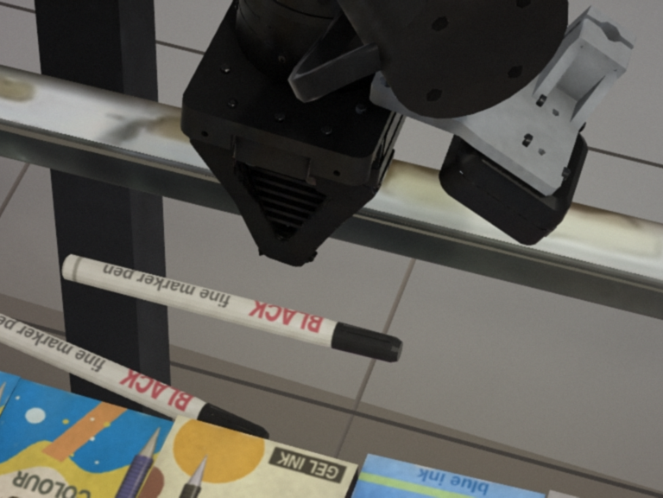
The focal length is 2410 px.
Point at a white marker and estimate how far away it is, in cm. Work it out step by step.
Position in the image: (267, 318)
Edge pixels: (63, 264), (332, 334)
Apparent span = sqrt((332 - 63)**2 + (334 - 264)**2) = 278 px
Physical span ~ 10.7 cm
Distance = focal length * physical span / apparent span = 2410 * 10.7 / 278 = 92.8 cm
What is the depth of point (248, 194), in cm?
83.6
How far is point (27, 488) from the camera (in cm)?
83.0
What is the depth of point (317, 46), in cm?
73.5
